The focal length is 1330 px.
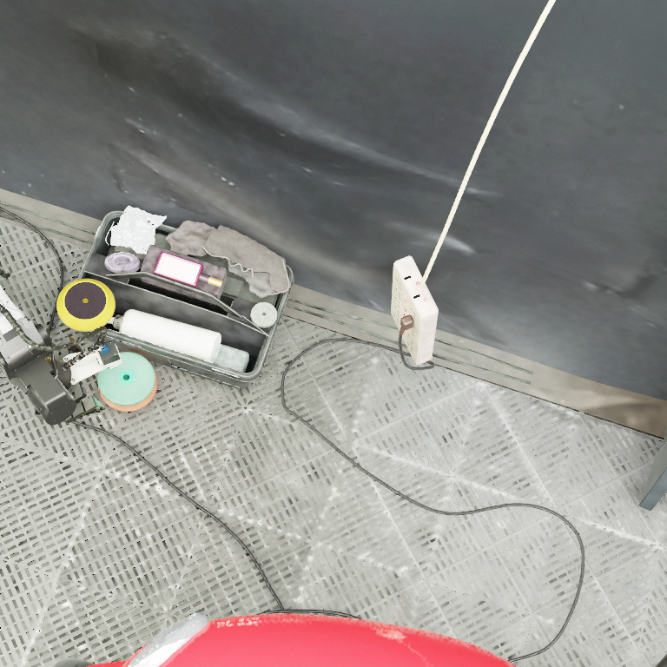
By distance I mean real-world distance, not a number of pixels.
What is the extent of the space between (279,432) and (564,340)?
545mm

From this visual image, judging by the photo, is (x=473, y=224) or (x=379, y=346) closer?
(x=473, y=224)

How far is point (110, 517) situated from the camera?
7.598 ft

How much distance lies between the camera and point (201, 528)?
2323mm

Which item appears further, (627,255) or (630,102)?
(627,255)

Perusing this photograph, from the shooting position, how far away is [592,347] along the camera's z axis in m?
2.411

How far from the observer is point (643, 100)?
1.727 meters

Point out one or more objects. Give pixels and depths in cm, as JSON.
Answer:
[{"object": "black power cord", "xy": [276, 610], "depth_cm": 226.7}, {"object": "off-white power strip", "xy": [412, 322], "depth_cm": 216.4}, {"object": "white plastic bag", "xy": [127, 236], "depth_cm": 240.4}, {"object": "white magenta rectangular block", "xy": [188, 273], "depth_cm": 231.7}, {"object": "grey rag", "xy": [242, 259], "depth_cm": 239.0}]

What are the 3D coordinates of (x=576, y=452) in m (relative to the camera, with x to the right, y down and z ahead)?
(0.448, 0.219, 2.450)

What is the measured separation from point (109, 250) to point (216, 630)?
1086 millimetres

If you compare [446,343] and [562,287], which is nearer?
[562,287]

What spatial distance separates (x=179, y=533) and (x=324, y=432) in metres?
0.319

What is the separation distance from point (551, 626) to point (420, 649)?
959 millimetres

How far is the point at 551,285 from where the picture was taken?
226.5 cm

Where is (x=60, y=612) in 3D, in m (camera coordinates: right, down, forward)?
(-0.461, 0.471, 2.237)

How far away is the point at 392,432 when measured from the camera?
2.428 m

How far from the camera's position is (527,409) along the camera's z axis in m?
2.471

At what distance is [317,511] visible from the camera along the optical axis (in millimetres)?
2352
